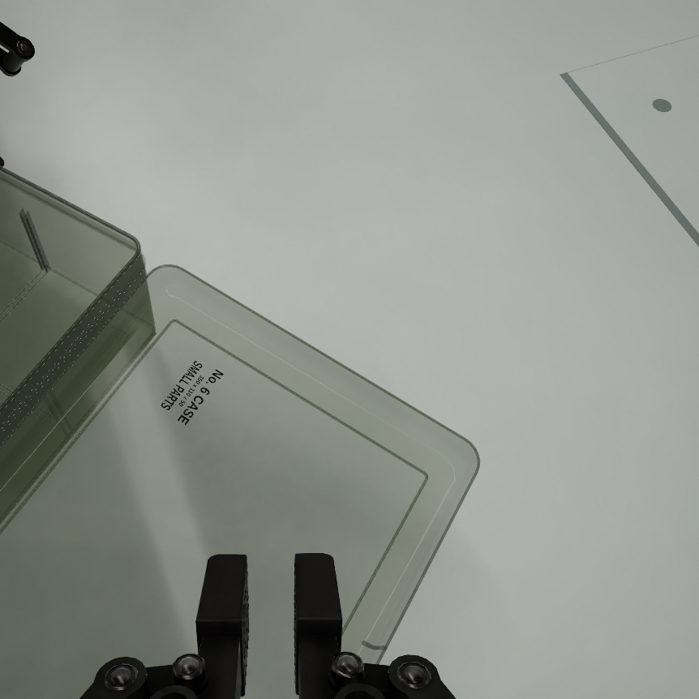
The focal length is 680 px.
In this image, pixel (173,403) sits on the gripper's left.
Measured along the approach axis, the fingertips are short of pixel (173,403) by 0.08 metres.
